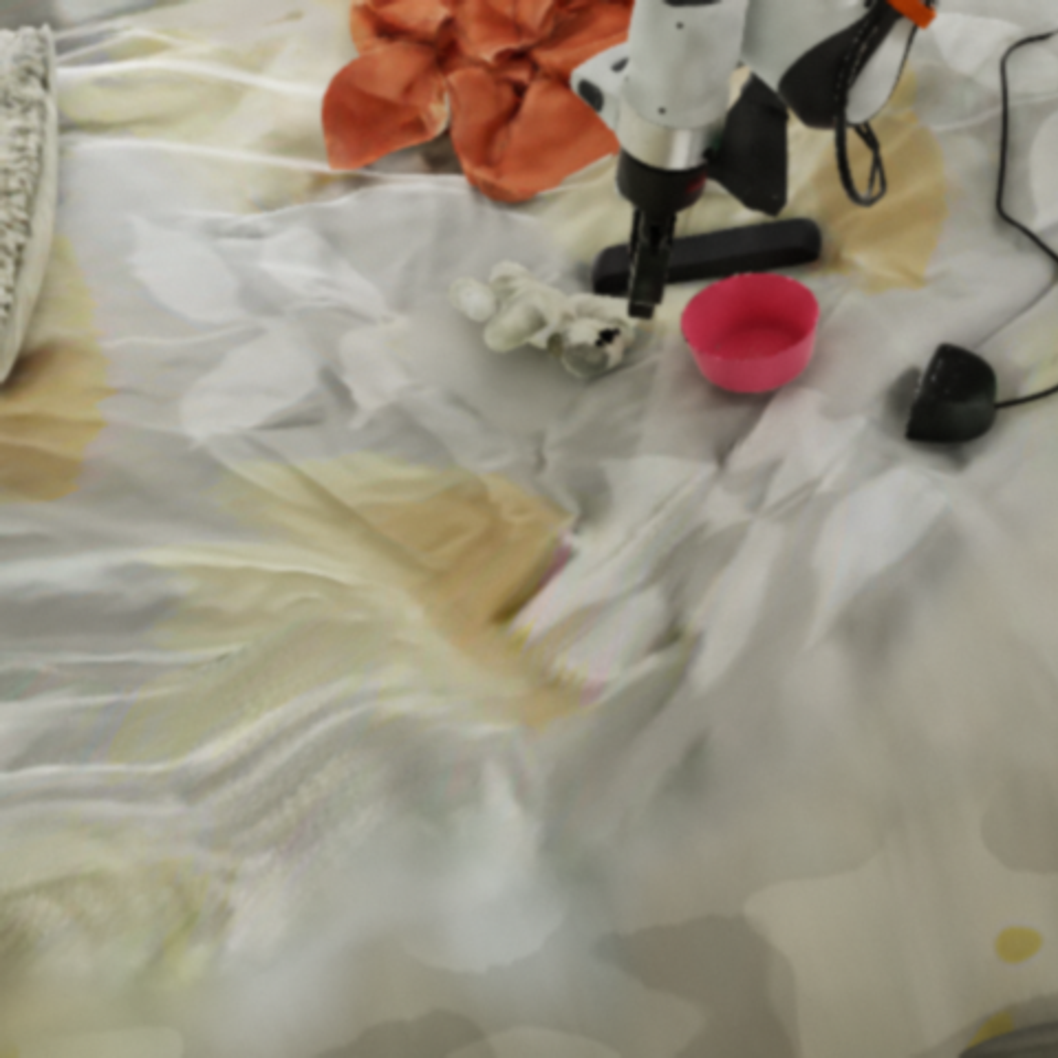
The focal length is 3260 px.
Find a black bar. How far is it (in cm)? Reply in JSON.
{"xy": [732, 261], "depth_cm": 293.0}
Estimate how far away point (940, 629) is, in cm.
258.2
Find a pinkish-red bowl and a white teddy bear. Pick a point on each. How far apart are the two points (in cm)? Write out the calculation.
Pinkish-red bowl: at (772, 318), depth ≈ 283.9 cm
White teddy bear: at (532, 303), depth ≈ 283.5 cm
Difference in the image plane ≈ 21.0 cm
Depth difference = 283.9 − 283.5 = 0.4 cm
Straight-line distance = √(difference in the image plane² + depth difference²) = √(21.0² + 0.4²) = 21.0 cm
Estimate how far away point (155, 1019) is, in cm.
241.4
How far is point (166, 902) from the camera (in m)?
2.458
